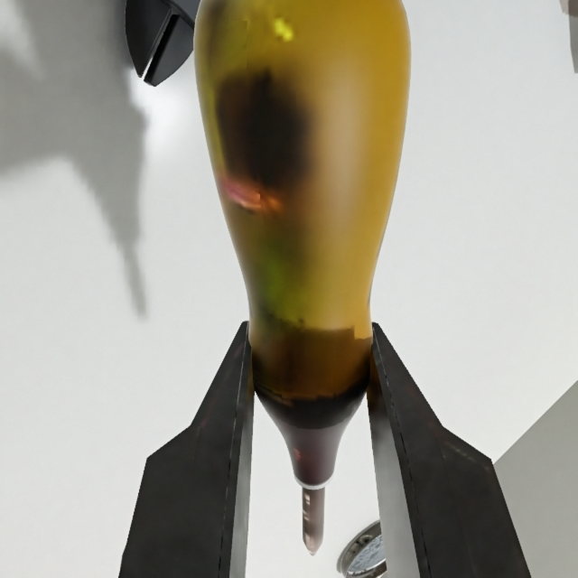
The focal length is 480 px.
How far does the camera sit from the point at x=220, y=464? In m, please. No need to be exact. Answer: 0.06 m.
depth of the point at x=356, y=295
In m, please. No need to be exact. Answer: 0.07 m.
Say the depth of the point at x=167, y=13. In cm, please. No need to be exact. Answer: 12 cm.
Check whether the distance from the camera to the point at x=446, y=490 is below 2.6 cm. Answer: No.
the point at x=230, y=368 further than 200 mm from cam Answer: No.
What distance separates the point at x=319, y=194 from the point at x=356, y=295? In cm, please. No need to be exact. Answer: 2 cm.
